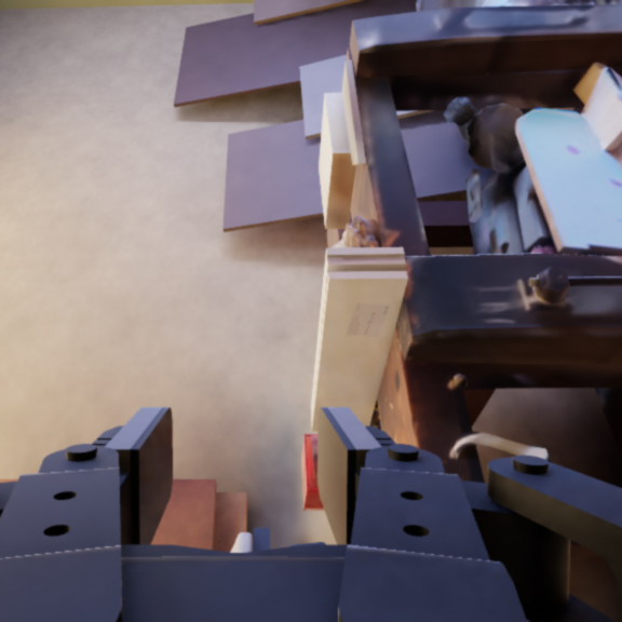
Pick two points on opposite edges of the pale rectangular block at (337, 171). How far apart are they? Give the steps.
True span ≈ 33.0 cm
Edges: (337, 92), (337, 228)
Apparent span = 228 - 92 = 136 px
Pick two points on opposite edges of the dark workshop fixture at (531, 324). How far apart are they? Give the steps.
True span ≈ 16.7 cm
Edges: (531, 254), (531, 363)
Apparent span = 363 - 254 = 109 px
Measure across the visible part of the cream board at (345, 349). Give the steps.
True span ≈ 11.7 cm
Edges: (319, 346), (388, 354)
Apparent span = sqrt((388 - 319)^2 + (354 - 346)^2) = 69 px
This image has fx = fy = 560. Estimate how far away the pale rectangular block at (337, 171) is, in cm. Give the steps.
Distance from the camera = focal length * true span / apparent span = 560 * 33.0 / 136 = 135.9 cm
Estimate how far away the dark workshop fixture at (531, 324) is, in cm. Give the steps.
Distance from the camera = focal length * true span / apparent span = 560 * 16.7 / 109 = 85.8 cm
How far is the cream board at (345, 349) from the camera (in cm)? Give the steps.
Distance from the camera = focal length * true span / apparent span = 560 * 11.7 / 69 = 95.0 cm
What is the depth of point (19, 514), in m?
0.058
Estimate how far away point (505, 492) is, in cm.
8.3
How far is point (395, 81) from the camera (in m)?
1.275
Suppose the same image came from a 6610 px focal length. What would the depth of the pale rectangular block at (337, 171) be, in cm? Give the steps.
Distance from the camera = focal length * true span / apparent span = 6610 * 33.0 / 136 = 1603.9 cm
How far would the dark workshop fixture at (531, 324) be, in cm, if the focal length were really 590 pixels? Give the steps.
Distance from the camera = focal length * true span / apparent span = 590 * 16.7 / 109 = 90.4 cm
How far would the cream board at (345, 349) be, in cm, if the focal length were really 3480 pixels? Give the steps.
Distance from the camera = focal length * true span / apparent span = 3480 * 11.7 / 69 = 590.1 cm
